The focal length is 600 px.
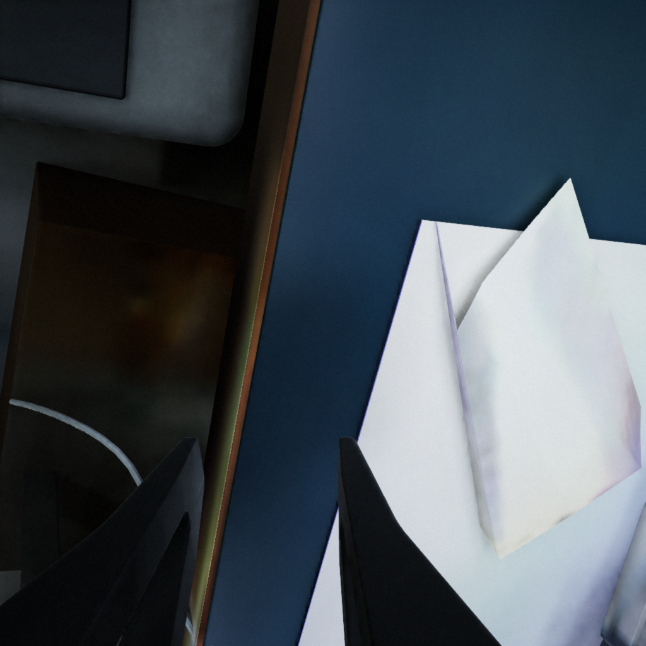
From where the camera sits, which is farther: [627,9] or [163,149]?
[163,149]

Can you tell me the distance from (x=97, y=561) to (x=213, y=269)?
1.716 ft

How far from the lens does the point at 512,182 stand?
21.0 centimetres

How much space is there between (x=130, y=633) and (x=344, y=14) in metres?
0.157

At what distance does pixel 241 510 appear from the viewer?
8.60 inches

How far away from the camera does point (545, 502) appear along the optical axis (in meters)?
0.266

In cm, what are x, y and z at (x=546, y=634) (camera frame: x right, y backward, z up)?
(12.6, -34.1, -17.7)

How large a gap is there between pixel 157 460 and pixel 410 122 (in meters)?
0.554

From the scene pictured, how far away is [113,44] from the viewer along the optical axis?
58.7cm

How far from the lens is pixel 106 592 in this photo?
78mm

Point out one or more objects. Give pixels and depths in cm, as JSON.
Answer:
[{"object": "folded paper", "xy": [575, 424], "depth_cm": 25.0}]

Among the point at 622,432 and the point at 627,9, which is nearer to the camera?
the point at 627,9

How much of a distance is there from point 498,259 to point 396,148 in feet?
0.197

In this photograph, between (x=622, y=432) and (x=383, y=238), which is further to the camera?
(x=622, y=432)

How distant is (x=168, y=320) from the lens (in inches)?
23.49

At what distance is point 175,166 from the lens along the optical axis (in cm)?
85.2

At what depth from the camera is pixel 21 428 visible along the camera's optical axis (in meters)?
0.579

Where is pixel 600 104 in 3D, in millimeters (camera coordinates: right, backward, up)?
(98, -213, 77)
